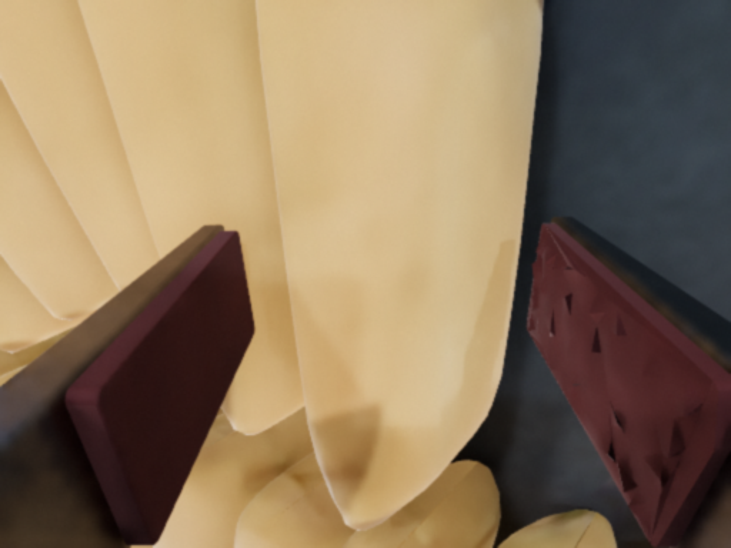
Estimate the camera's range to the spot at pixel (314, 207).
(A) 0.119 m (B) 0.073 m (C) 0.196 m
B
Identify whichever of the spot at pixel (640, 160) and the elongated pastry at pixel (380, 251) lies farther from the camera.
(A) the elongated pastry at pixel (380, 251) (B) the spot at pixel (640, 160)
B
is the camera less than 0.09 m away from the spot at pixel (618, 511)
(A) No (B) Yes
A
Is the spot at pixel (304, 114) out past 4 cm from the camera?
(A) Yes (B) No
A
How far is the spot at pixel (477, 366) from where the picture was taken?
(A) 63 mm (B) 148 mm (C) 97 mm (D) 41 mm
C
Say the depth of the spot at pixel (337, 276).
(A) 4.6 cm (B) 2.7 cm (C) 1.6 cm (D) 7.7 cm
D
